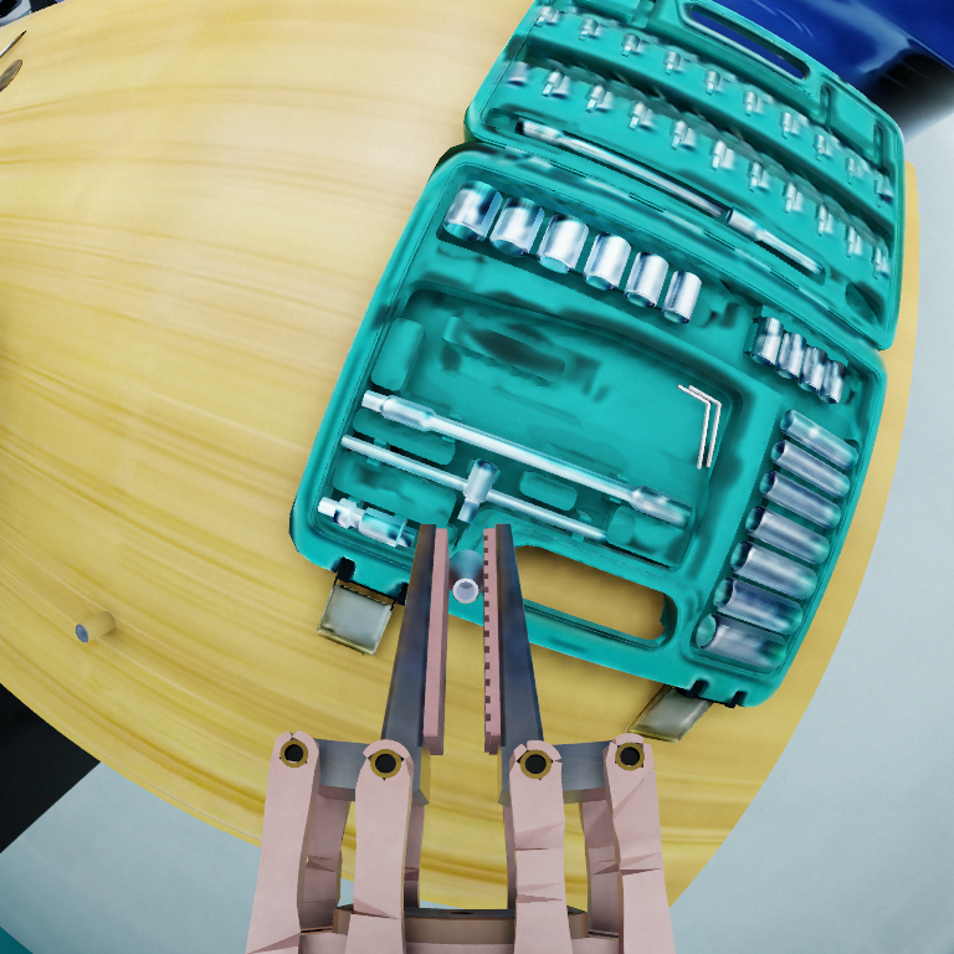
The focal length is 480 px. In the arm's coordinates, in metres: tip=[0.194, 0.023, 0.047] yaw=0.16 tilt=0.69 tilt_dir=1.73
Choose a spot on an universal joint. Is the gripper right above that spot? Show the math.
Universal joint: at (386, 527)
Going straight down, the gripper lands at: (468, 522)
Gap right in the picture ≈ -0.032 m
Gap up in the picture ≈ -0.002 m
Picture right, in the arm's axes = (cos(yaw), sin(yaw)) = (cos(0.16), sin(0.16)) = (0.987, 0.159)
Picture up, in the arm's axes = (-sin(yaw), cos(yaw)) = (-0.159, 0.987)
Move = gap right × picture right + gap up × picture up = -0.032 × (0.987, 0.159) + (-0.002) × (-0.159, 0.987) = (-0.031, -0.007) m
New position = tip + move = (0.194, 0.023) + (-0.031, -0.007) = (0.163, 0.016) m
Length of the move = √((-0.031)² + (-0.007)²) = 0.032 m
Lined up (within 0.02 m)? 0.032 ≥ 0.02, so no
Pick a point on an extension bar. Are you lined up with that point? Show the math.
Extension bar: at (657, 501)
Going straight down, the gripper lands at: (468, 522)
Gap right in the picture ≈ 0.077 m
Gap up in the picture ≈ 0.009 m
Picture right, in the arm's axes = (cos(yaw), sin(yaw)) = (cos(0.16), sin(0.16)) = (0.987, 0.159)
Picture up, in the arm's axes = (-sin(yaw), cos(yaw)) = (-0.159, 0.987)
Move = gap right × picture right + gap up × picture up = 0.077 × (0.987, 0.159) + 0.009 × (-0.159, 0.987) = (0.075, 0.021) m
New position = tip + move = (0.194, 0.023) + (0.075, 0.021) = (0.269, 0.044) m
Length of the move = √(0.075² + 0.021²) = 0.078 m
Lined up (within 0.02 m)? 0.078 ≥ 0.02, so no
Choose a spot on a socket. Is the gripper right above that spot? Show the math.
Socket: at (687, 298)
Going straight down, the gripper lands at: (468, 522)
Gap right in the picture ≈ 0.093 m
Gap up in the picture ≈ 0.094 m
Picture right, in the arm's axes = (cos(yaw), sin(yaw)) = (cos(0.16), sin(0.16)) = (0.987, 0.159)
Picture up, in the arm's axes = (-sin(yaw), cos(yaw)) = (-0.159, 0.987)
Move = gap right × picture right + gap up × picture up = 0.093 × (0.987, 0.159) + 0.094 × (-0.159, 0.987) = (0.077, 0.108) m
New position = tip + move = (0.194, 0.023) + (0.077, 0.108) = (0.271, 0.131) m
Length of the move = √(0.077² + 0.108²) = 0.133 m
Lined up (within 0.02 m)? 0.133 ≥ 0.02, so no
